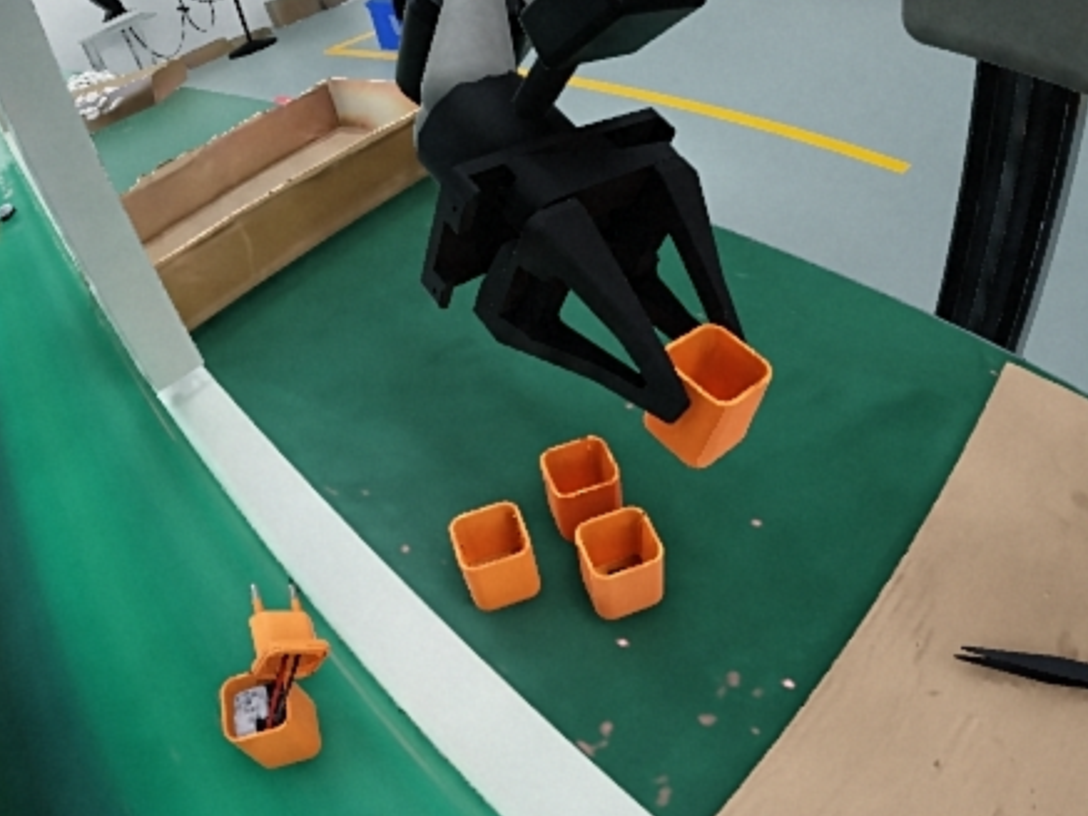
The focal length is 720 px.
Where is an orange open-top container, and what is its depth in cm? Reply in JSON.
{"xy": [725, 381], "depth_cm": 25.5}
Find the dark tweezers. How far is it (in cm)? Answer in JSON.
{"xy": [1029, 667], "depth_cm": 23.4}
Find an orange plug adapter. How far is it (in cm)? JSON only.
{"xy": [267, 730], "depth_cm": 26.8}
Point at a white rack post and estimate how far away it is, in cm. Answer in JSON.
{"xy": [31, 108], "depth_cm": 34.6}
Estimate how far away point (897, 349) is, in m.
0.394
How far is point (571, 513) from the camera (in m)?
0.327
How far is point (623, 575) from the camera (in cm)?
28.6
